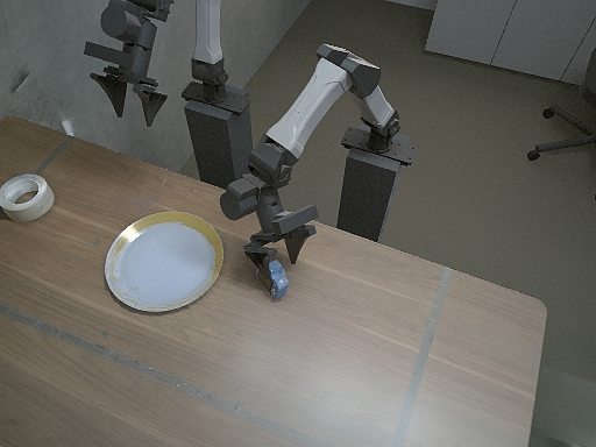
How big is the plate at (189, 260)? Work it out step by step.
Real span ≈ 25.9 cm
Edge pixels: (107, 280), (221, 242)
Apparent span = √((221 - 107)² + (280 - 242)²) = 120 px
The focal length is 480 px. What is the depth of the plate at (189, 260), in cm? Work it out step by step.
Depth = focal length · real span / apparent span = 480 · 25.9 / 120 = 103.6 cm
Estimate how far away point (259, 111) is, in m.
2.658
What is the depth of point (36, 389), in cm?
91.9
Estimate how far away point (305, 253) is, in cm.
110.6
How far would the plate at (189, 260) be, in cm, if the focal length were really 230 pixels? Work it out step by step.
Depth = focal length · real span / apparent span = 230 · 25.9 / 120 = 49.6 cm
